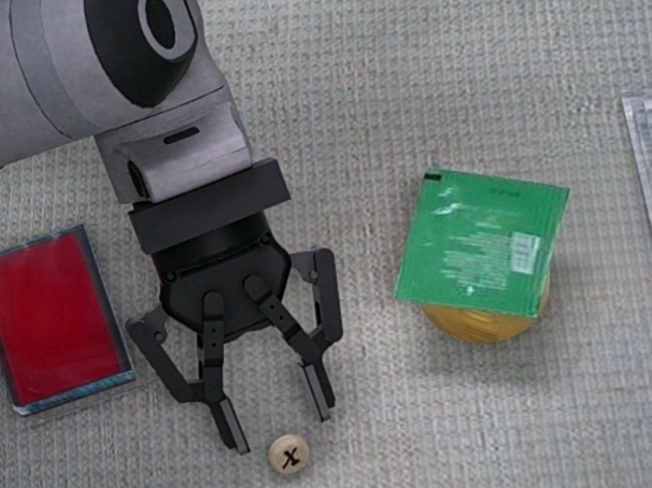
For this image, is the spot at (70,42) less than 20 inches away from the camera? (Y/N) N
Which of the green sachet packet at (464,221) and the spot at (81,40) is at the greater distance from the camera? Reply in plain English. Comparing the green sachet packet at (464,221) with the spot at (81,40), the object at greater depth is the green sachet packet at (464,221).
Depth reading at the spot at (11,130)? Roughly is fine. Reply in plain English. The distance from the camera to the spot at (11,130) is 46 inches.
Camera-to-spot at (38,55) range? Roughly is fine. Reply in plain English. In camera coordinates, the spot at (38,55) has a depth of 46 inches.
